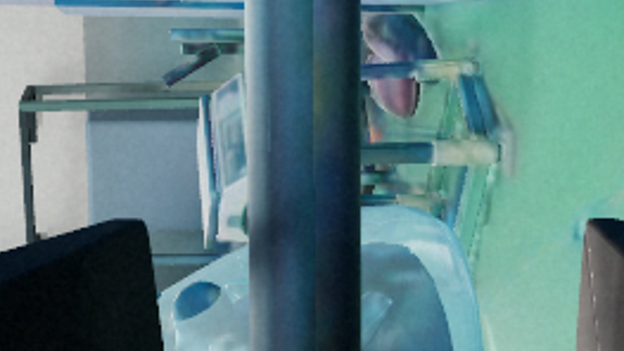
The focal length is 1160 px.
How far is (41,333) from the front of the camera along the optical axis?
7.0 cm

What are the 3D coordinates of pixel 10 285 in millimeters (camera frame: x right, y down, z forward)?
(-16, 6, 65)

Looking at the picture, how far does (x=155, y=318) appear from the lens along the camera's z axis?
96 mm

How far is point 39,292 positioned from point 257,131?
0.02 metres

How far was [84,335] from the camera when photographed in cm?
7.7

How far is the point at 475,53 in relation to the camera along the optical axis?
2046mm

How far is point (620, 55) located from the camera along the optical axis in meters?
1.45

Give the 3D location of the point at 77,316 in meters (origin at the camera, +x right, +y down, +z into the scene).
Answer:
(-0.015, 0.009, 0.075)

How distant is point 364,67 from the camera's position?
78.38 inches

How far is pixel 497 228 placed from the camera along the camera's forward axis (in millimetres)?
1948

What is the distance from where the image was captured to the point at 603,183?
4.956 ft

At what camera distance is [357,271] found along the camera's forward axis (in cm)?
8.1

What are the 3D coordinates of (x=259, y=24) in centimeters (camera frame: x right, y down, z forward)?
(-0.3, -1.0, 7.8)
